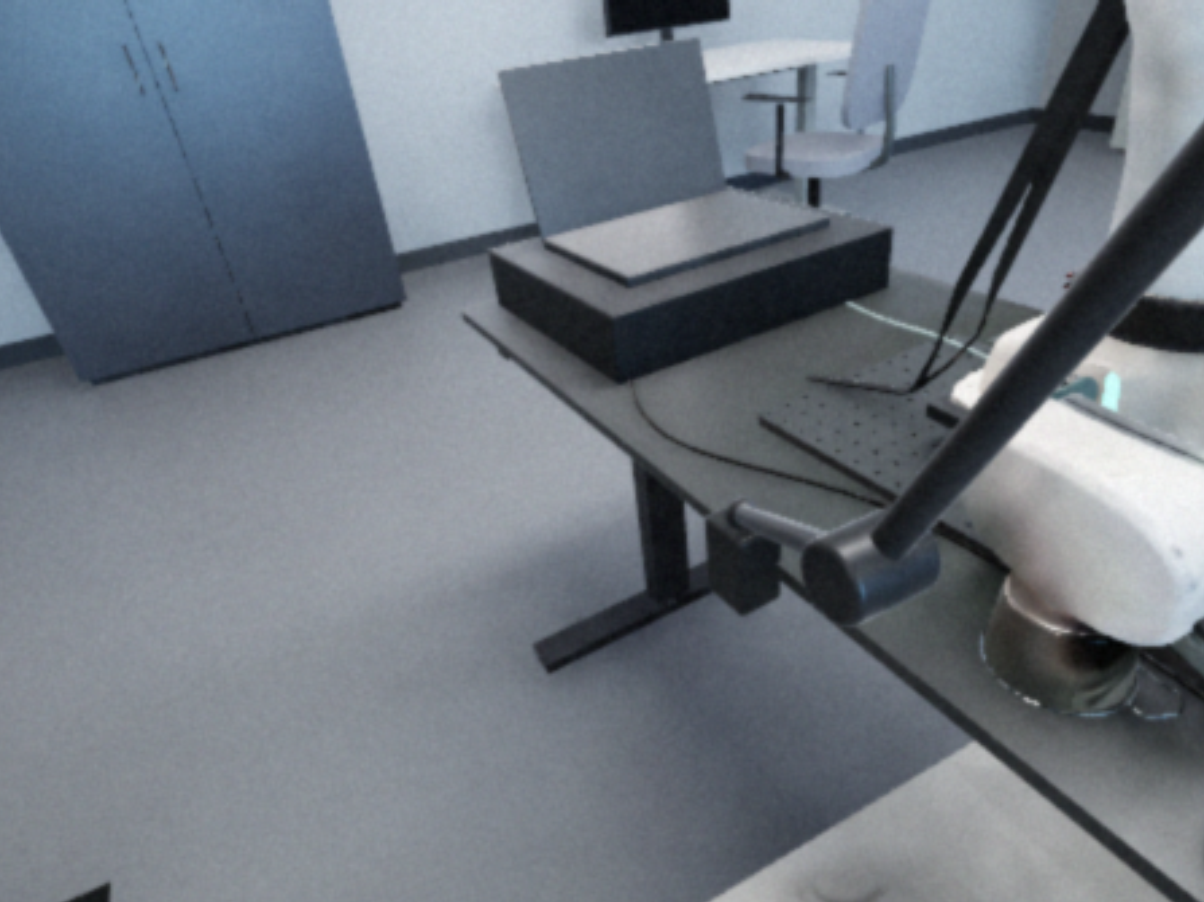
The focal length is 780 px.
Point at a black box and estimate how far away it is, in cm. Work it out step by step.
Pixel: (534, 284)
Endpoints: (528, 323), (893, 228)
Span in pixels = sqrt((893 - 528)^2 + (323 - 228)^2) = 377 px
True span: about 51.2 cm
Distance from the camera = focal length * true span / span in pixels = 780 * 51.2 / 377 = 105.9 cm
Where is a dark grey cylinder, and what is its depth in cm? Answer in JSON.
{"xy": [1038, 634], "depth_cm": 47.8}
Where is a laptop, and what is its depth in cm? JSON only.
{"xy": [602, 157], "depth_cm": 113.1}
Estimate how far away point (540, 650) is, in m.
1.493
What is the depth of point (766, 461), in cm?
76.4
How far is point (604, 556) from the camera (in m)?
1.772
